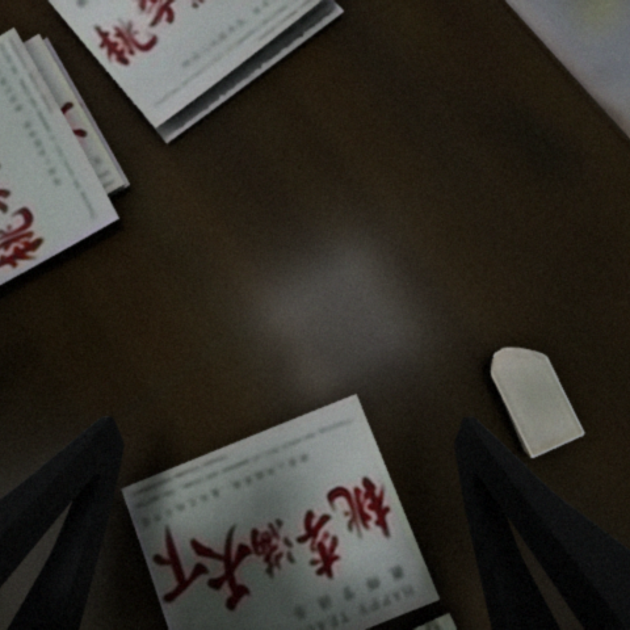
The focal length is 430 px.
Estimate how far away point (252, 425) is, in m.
0.20
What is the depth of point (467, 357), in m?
0.20
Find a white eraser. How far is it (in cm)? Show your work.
Location: (529, 383)
Edges: (511, 346), (556, 447)
Apparent size = √((556 − 511)² + (447 − 346)²) = 111 px
Actual size ≈ 4.5 cm
Distance from the camera = focal length × actual size / apparent size = 430 × 4.5 / 111 = 17.4 cm
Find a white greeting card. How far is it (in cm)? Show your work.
Location: (326, 547)
Edges: (157, 593), (397, 496)
Apparent size = √((397 − 157)² + (593 − 496)²) = 259 px
Actual size ≈ 11.0 cm
Distance from the camera = focal length × actual size / apparent size = 430 × 11.0 / 259 = 18.3 cm
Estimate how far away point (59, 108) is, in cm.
20.5
